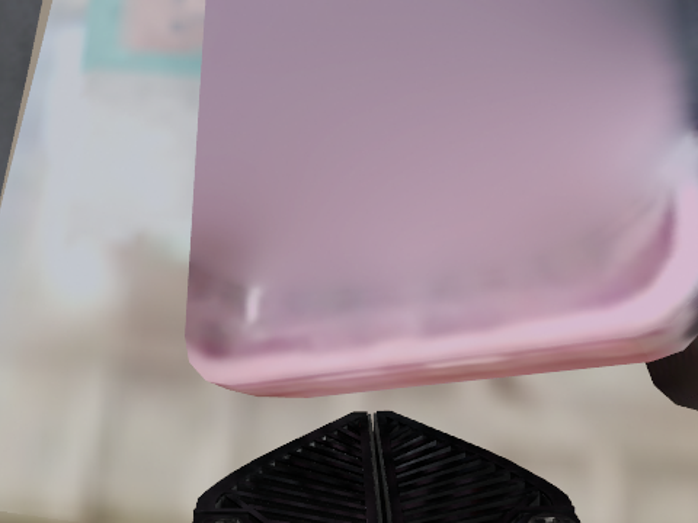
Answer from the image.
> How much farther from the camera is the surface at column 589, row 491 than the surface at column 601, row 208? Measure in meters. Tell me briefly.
Around 0.032 m, I think.
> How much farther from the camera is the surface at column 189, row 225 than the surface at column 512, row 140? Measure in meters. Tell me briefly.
Around 0.033 m, I think.
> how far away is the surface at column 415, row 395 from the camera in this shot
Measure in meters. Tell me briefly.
That's 0.210 m.
